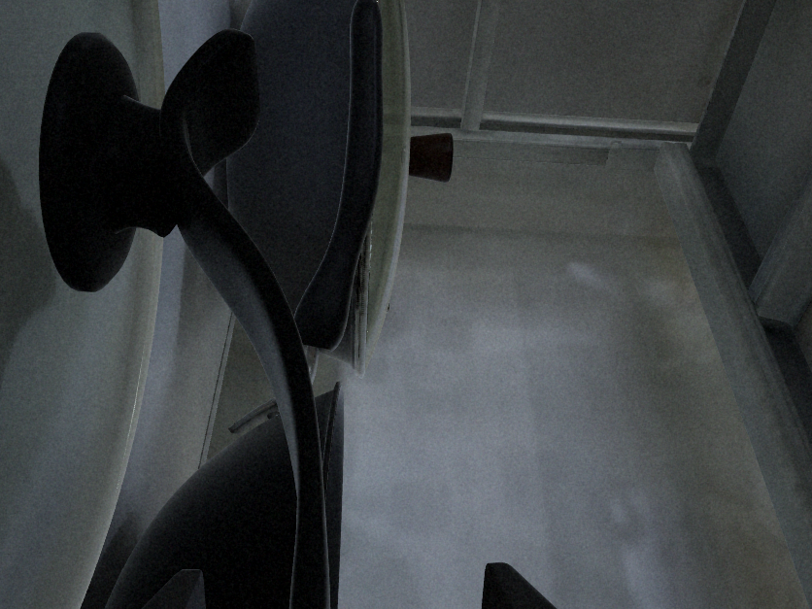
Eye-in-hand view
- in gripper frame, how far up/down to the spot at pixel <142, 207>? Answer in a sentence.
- The up/down move of the end effector in its own frame that lines it up with the spot at pixel <142, 207> is 2.7 centimeters up.
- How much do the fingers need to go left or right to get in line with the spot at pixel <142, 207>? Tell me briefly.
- For the spot at pixel <142, 207>: 4.3 centimeters to the left.
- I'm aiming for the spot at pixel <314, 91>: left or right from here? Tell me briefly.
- Left for the spot at pixel <314, 91>.
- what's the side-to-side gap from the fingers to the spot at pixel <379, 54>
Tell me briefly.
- About 2.0 centimeters to the right, I think.
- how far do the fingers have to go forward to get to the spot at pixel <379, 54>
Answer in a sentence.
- The spot at pixel <379, 54> is 31.7 centimeters ahead.
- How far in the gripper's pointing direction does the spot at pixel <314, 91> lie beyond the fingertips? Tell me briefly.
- Around 39.1 centimeters forward.
